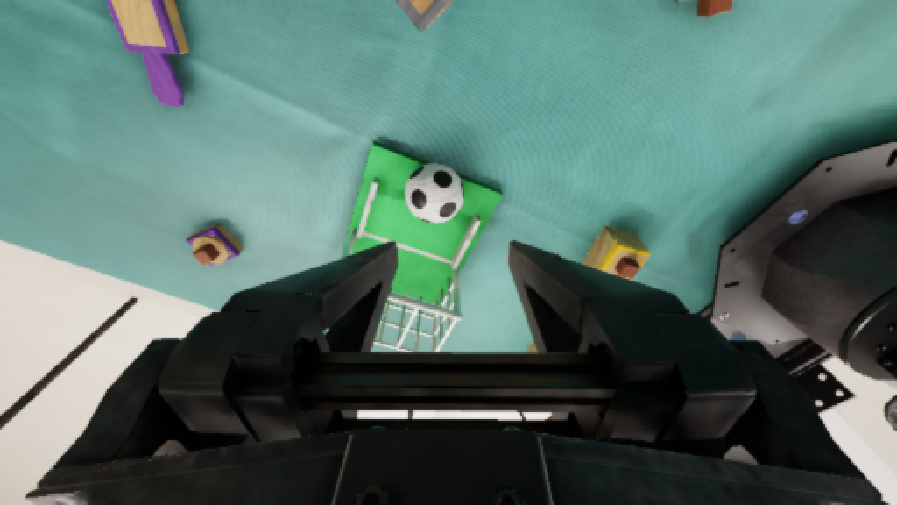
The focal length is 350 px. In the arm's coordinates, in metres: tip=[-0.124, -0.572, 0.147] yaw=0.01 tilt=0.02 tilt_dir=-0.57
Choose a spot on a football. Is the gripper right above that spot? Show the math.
Football: pixel (438, 192)
Going straight down, the gripper lands at: (452, 152)
Offset right in the picture ≈ -0.009 m
Offset up in the picture ≈ -0.010 m
Picture right, in the arm's axes = (cos(yaw), sin(yaw)) = (cos(0.01), sin(0.01)) = (1.000, 0.010)
Picture up, in the arm's axes = (-sin(yaw), cos(yaw)) = (-0.010, 1.000)
Move = offset right × picture right + offset up × picture up = -0.009 × (1.000, 0.010) + (-0.010) × (-0.010, 1.000) = (-0.009, -0.010) m
Target = tip + move = (-0.124, -0.572) + (-0.009, -0.010) = (-0.133, -0.582) m
Distance to move = √((-0.009)² + (-0.010)²) = 0.013 m
Lined up (within 0.02 m)? 0.013 < 0.02, so yes
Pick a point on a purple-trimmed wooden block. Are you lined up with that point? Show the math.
Purple-trimmed wooden block: pixel (158, 20)
Going straight down, the gripper lands at: (452, 152)
Offset right in the picture ≈ -0.176 m
Offset up in the picture ≈ 0.091 m
Picture right, in the arm's axes = (cos(yaw), sin(yaw)) = (cos(0.01), sin(0.01)) = (1.000, 0.010)
Picture up, in the arm's axes = (-sin(yaw), cos(yaw)) = (-0.010, 1.000)
Move = offset right × picture right + offset up × picture up = -0.176 × (1.000, 0.010) + 0.091 × (-0.010, 1.000) = (-0.177, 0.089) m
Target = tip + move = (-0.124, -0.572) + (-0.177, 0.089) = (-0.301, -0.483) m
Distance to move = √((-0.177)² + 0.089²) = 0.198 m
Lined up (within 0.02 m)? 0.198 ≥ 0.02, so no
